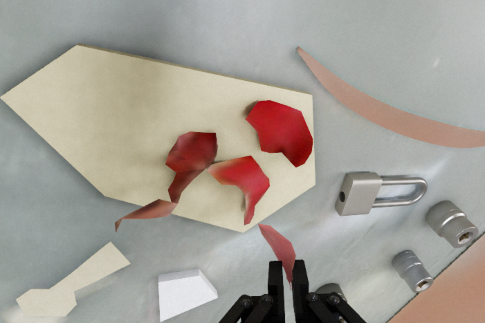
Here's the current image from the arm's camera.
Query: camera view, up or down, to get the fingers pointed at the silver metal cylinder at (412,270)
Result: down
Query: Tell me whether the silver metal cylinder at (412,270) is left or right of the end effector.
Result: right
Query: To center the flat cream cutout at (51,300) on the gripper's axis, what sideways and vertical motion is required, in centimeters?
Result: left 21.9, then down 10.4
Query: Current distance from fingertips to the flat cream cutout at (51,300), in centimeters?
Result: 25.6
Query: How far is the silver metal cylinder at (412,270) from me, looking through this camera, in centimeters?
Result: 39.5
